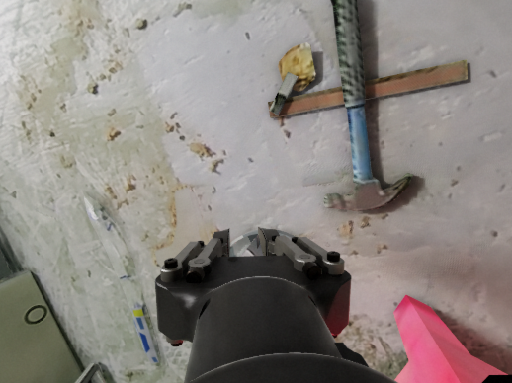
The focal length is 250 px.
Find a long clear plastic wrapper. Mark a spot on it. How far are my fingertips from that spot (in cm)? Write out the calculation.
Where the fingertips would meet: pixel (243, 230), depth ≈ 23.6 cm
Long clear plastic wrapper: pixel (106, 231), depth ≈ 48.2 cm
Forward = object depth − fingertip depth = 48.2 − 23.6 = 24.6 cm
Right of the fingertips ≈ -26.2 cm
Down from the fingertips ≈ 3.6 cm
Distance = √(forward² + right² + down²) = √(24.6² + (-26.2)² + 3.6²) = 36.1 cm
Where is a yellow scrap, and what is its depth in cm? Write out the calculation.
Position in the image: (294, 60)
Opposite edges: (279, 71), (314, 65)
Apparent size = √((314 − 279)² + (71 − 65)²) = 36 px
Actual size ≈ 4.6 cm
Distance from the camera = focal length × actual size ÷ apparent size = 250 × 4.6 ÷ 36 = 31.9 cm
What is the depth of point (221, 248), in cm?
16.1
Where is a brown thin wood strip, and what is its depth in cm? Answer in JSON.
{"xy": [427, 81], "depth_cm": 30.6}
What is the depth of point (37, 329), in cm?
54.7
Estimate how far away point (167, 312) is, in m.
0.111
